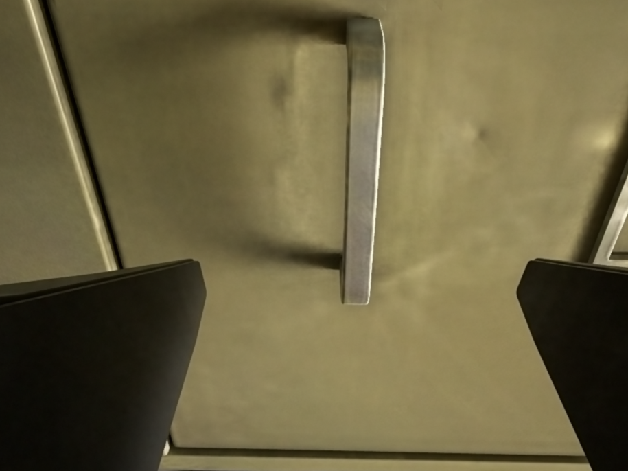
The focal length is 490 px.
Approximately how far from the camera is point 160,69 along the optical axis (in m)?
0.15

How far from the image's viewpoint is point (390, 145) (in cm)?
16.5

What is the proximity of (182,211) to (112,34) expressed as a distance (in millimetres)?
64

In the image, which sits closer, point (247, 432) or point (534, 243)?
point (534, 243)

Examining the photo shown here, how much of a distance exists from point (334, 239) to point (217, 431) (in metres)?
0.14

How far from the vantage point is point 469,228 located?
0.601ft

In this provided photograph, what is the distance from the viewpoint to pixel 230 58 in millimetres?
151

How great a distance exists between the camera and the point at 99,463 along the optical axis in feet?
0.22

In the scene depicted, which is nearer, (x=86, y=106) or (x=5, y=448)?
(x=5, y=448)

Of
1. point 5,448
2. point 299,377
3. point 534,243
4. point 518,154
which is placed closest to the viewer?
point 5,448

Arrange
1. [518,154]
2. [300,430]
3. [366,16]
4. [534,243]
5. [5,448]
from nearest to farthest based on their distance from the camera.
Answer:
1. [5,448]
2. [366,16]
3. [518,154]
4. [534,243]
5. [300,430]

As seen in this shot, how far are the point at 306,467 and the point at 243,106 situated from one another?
204 mm

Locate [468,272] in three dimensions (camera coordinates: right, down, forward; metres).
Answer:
(0.062, 0.015, 0.195)

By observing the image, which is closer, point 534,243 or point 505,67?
point 505,67

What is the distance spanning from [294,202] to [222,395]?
0.12 metres

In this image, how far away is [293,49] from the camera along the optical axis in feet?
0.49

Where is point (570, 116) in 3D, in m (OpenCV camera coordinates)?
(0.083, -0.039, 0.157)

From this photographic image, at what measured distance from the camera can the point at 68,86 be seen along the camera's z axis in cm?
16.0

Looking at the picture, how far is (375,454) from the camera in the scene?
26.8 centimetres

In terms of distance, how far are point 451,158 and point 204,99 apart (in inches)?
3.35

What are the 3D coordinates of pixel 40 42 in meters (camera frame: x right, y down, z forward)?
(-0.081, -0.057, 0.146)

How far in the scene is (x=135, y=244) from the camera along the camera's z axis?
0.634 ft

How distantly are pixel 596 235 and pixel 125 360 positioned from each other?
174 mm
